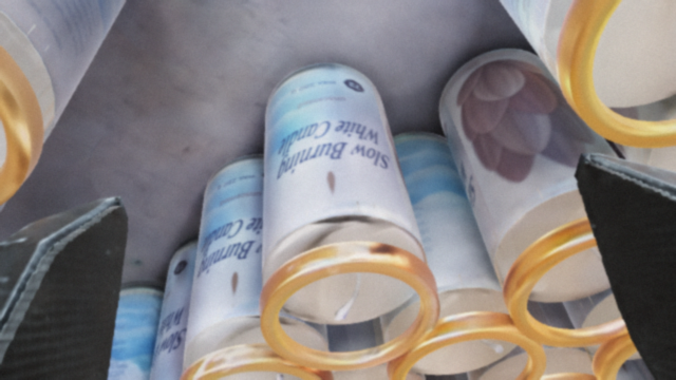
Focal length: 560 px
What's the depth to the candle jar at [358, 227]? 20.5cm
Is the point at [351, 322] in excess of 10cm from the lens? yes
Find the distance between the point at [156, 303] and the candle jar at [358, 227]. 23.1cm
